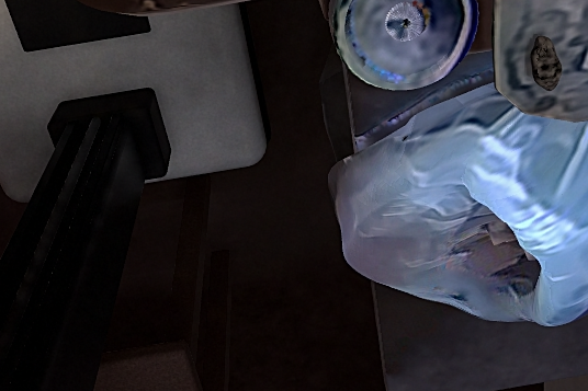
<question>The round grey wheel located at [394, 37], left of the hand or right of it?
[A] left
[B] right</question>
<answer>B</answer>
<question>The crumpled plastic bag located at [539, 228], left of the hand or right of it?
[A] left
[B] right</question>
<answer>B</answer>
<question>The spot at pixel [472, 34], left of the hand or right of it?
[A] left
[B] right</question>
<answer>B</answer>
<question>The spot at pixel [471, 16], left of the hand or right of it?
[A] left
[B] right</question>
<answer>B</answer>
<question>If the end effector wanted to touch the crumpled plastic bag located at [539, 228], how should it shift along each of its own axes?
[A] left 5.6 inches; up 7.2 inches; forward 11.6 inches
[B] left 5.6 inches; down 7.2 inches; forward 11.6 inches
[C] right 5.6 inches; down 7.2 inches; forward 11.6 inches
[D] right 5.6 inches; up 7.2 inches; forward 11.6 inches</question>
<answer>C</answer>
